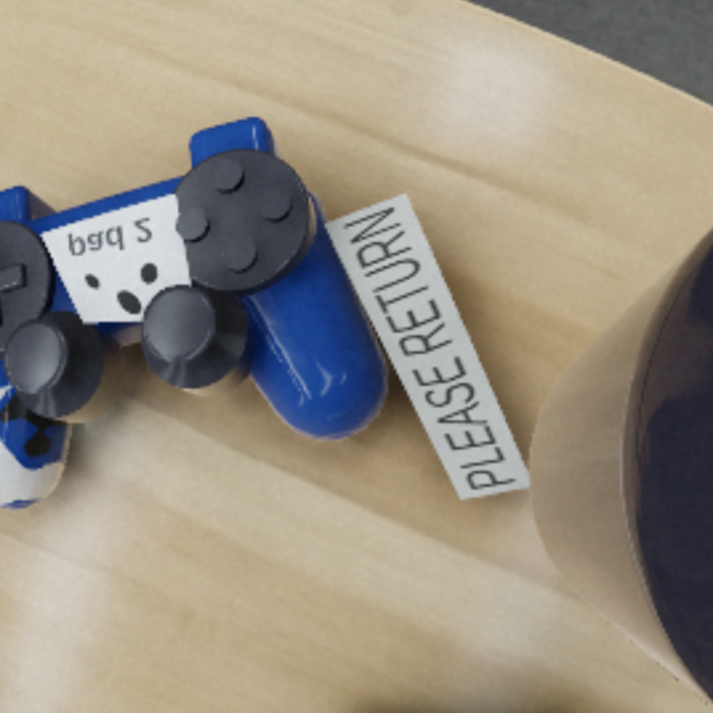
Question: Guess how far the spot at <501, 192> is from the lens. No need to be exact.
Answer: The depth is 0.26 m.

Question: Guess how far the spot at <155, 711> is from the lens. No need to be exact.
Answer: The depth is 0.24 m.

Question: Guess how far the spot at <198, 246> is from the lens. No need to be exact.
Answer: The depth is 0.22 m.

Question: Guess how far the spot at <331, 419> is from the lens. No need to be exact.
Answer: The depth is 0.22 m.

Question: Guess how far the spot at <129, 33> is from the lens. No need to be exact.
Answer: The depth is 0.28 m.

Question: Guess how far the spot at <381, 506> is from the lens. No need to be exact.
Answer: The depth is 0.25 m.

